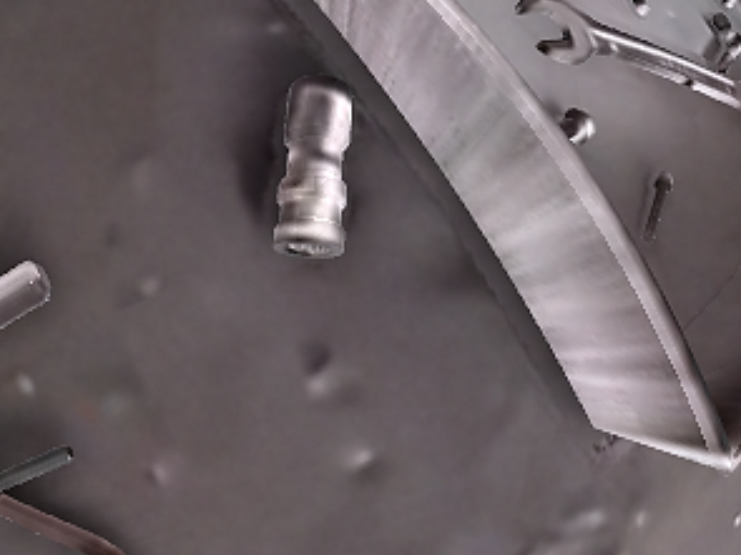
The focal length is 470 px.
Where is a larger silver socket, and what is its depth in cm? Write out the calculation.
Pixel: (320, 159)
Edge pixels: (286, 164), (340, 167)
Size in the image = sqrt((340 - 286)^2 + (167 - 164)^2) = 54 px
Physical size: about 1.3 cm
Distance = focal length * physical size / size in the image = 470 * 1.3 / 54 = 11.3 cm
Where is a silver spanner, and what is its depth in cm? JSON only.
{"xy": [586, 41], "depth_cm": 13.8}
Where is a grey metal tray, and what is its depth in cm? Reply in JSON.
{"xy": [656, 332], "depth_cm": 7.7}
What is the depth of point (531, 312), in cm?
12.5
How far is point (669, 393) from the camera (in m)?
0.083
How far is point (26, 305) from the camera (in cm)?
9.9
